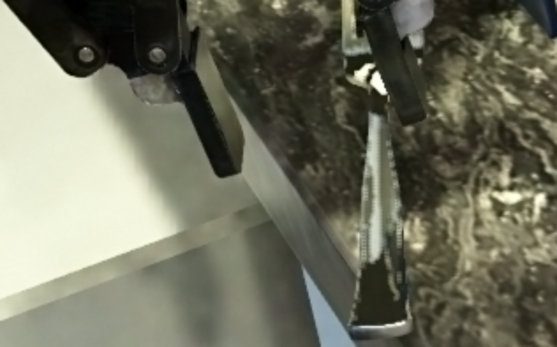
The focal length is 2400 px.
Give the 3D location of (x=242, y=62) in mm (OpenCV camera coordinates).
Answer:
(-11, -35, 755)

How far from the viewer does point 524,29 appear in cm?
73.8

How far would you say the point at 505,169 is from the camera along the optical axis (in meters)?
0.679

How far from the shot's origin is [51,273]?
991 millimetres

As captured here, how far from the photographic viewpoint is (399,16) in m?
0.634

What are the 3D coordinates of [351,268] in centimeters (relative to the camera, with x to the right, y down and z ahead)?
(2.0, 2.6, 65.6)

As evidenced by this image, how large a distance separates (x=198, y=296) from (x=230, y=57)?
100 mm

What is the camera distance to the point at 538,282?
0.633 meters

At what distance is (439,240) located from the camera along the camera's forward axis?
0.657m

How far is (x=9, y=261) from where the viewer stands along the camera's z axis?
100.4 centimetres

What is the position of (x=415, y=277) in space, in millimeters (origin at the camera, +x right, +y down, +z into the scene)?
(37, 28, 646)

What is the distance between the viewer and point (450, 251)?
652 mm

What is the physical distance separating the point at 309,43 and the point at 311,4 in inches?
0.94

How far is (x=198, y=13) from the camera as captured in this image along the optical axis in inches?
30.96
